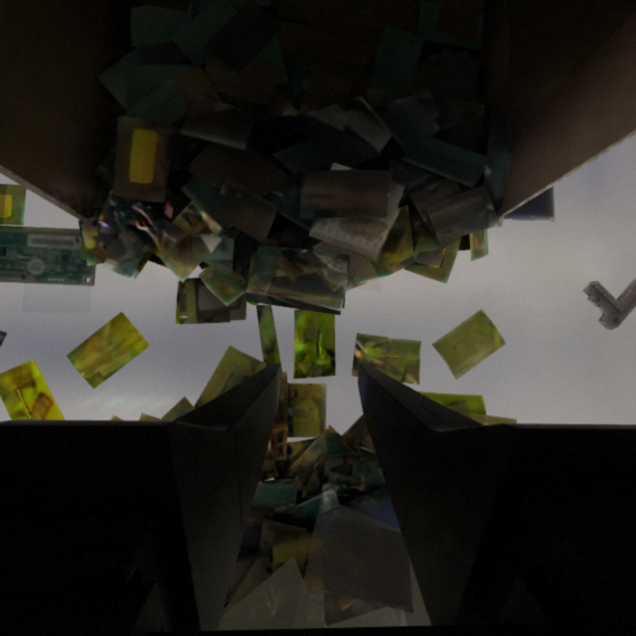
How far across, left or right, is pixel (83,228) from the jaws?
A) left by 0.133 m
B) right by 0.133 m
A) left by 0.133 m
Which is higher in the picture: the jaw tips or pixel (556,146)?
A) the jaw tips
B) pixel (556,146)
B) pixel (556,146)
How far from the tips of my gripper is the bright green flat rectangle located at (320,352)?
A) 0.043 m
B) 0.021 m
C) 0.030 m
A) 0.043 m
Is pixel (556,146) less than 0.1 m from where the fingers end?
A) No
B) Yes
A) No
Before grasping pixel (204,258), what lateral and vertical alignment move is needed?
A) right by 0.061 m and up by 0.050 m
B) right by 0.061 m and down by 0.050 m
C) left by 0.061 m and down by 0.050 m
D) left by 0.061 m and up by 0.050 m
D) left by 0.061 m and up by 0.050 m
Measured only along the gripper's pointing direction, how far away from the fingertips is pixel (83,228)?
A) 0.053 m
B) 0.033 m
A) 0.053 m
